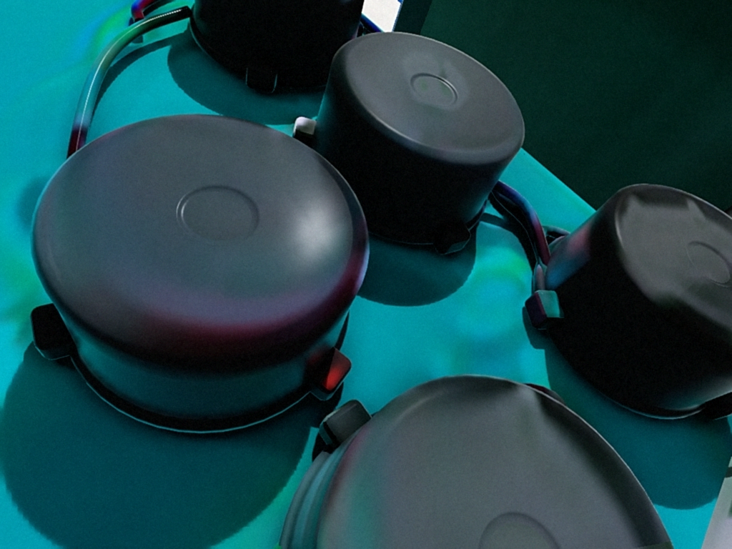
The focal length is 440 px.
Compute the depth of the black cylinder seen at column 406, row 117 in camera coordinates. Measure in cm. Answer: 14
Can you estimate how far pixel column 332, row 423 is from the black cylinder seen at column 406, row 117, in cm? Answer: 9
What's the camera's distance to pixel column 332, row 423, in cm? Answer: 11
What is the depth value of pixel column 387, row 23, in cm? Answer: 179
How far is pixel column 211, row 201 from me, looking through this camera, in cm? Answer: 10
How far apart are pixel column 119, row 256 and pixel column 142, row 390 in real space, point to point, in cm? Answer: 3
I need to know which is nearer the camera, pixel column 600, row 347 or pixel column 142, row 390. Answer: pixel column 142, row 390
